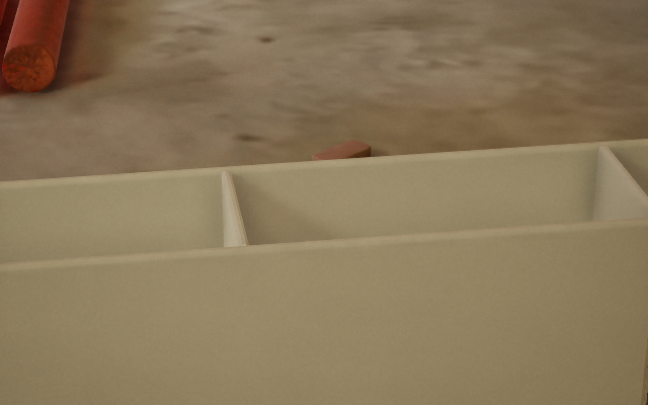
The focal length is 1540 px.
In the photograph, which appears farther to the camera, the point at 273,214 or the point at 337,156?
the point at 337,156

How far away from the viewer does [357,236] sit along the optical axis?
0.479 m

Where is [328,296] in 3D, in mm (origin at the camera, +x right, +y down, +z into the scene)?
(1, 26, 425)

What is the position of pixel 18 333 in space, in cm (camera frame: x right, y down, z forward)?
(-8.2, 3.5, 41.5)

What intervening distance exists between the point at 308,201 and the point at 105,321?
83 millimetres

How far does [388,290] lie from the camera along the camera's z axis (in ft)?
1.401

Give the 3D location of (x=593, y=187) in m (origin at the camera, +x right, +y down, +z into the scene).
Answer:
(0.085, -0.005, 0.485)

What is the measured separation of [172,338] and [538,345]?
0.344 feet

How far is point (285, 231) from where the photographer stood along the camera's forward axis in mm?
474

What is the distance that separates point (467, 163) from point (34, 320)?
143 mm

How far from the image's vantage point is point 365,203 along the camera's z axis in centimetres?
47.4

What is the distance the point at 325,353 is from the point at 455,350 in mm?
37

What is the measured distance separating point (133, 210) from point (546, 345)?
0.423 feet

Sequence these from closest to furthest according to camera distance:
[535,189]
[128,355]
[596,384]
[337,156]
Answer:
1. [128,355]
2. [596,384]
3. [535,189]
4. [337,156]

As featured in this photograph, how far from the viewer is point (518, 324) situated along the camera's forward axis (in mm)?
438

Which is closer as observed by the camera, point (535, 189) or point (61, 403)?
point (61, 403)

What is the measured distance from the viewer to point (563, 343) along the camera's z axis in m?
0.443

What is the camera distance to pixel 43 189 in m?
0.455

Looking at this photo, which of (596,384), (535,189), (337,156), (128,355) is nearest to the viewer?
(128,355)

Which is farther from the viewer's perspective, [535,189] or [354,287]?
[535,189]

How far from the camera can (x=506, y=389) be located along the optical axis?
44.7 centimetres

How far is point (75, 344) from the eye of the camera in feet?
1.375

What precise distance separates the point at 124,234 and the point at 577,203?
142mm
